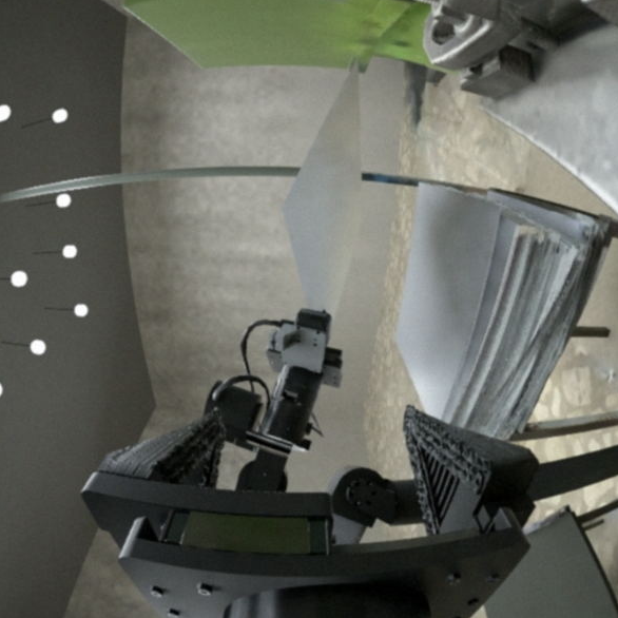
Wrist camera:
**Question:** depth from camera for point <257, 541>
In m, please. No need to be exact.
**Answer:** 0.06 meters.

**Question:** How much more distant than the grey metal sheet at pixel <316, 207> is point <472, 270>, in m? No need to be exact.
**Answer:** 0.09 meters.

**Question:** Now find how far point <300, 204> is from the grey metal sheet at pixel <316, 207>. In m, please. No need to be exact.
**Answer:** 0.06 meters.

